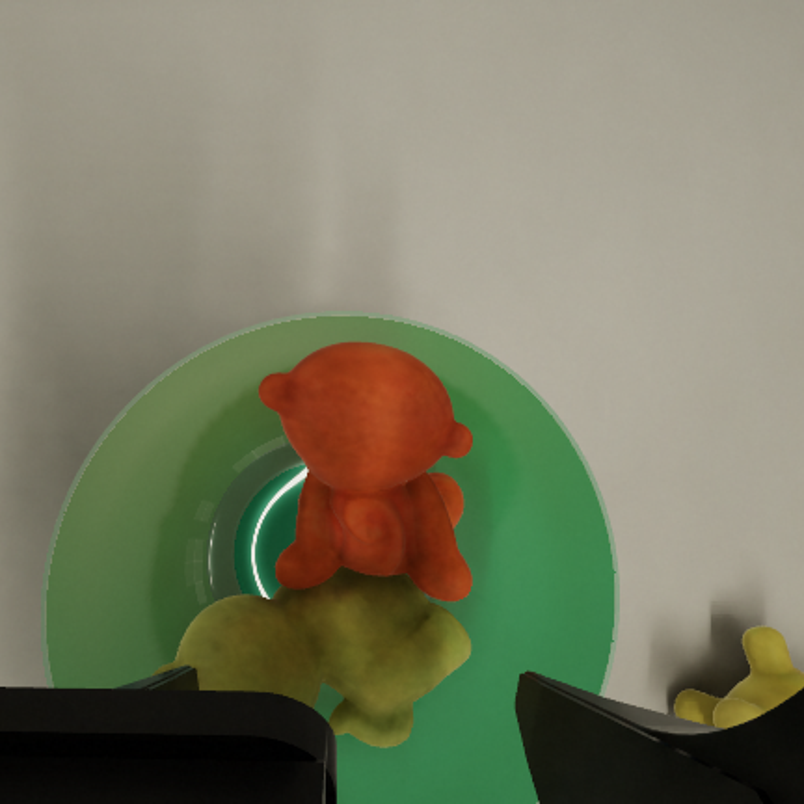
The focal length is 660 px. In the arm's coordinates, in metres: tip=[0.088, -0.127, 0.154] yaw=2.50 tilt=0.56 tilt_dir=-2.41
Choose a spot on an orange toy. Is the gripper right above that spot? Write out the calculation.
Orange toy: pixel (345, 402)
Where the gripper would land: (336, 619)
Gap right in the image ≈ -0.002 m
Gap up in the image ≈ 0.067 m
Image right, in the arm's axes = (cos(yaw), sin(yaw)) = (cos(2.50), sin(2.50)) = (-0.801, 0.598)
Image up, in the arm's axes = (-sin(yaw), cos(yaw)) = (-0.598, -0.801)
Move = gap right * image right + gap up * image up = -0.002 * (-0.801, 0.598) + 0.067 * (-0.598, -0.801) = (-0.038, -0.055) m
Goal = tip + move = (0.088, -0.127) + (-0.038, -0.055) = (0.050, -0.182) m
Length of the move = sqrt((-0.038)^2 + (-0.055)^2) = 0.067 m
Lined up (within 0.02 m)? 0.067 >= 0.02, so no
